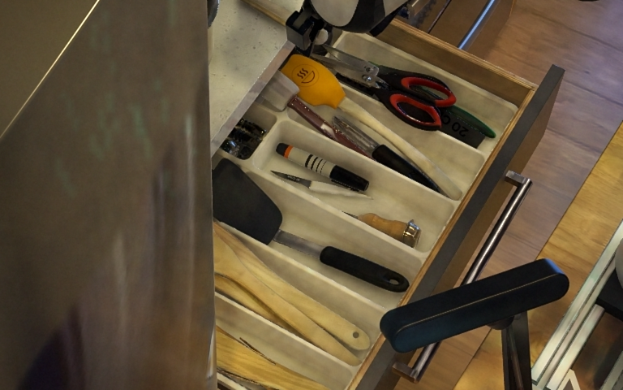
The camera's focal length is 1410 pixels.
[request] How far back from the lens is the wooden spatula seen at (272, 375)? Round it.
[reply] That's 1.7 m.
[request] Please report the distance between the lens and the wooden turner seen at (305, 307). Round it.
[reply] Around 1.8 m.
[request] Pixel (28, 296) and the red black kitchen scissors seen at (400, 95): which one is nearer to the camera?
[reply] pixel (28, 296)
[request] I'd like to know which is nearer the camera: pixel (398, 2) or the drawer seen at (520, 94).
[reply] Pretty sure it's pixel (398, 2).
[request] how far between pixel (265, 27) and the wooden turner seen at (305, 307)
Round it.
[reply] Looks like 0.4 m.
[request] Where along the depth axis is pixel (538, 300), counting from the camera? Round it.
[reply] Approximately 1.3 m.
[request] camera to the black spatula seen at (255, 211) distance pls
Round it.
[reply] Somewhere near 1.9 m.
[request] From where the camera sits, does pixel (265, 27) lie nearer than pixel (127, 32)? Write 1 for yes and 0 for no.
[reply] 0
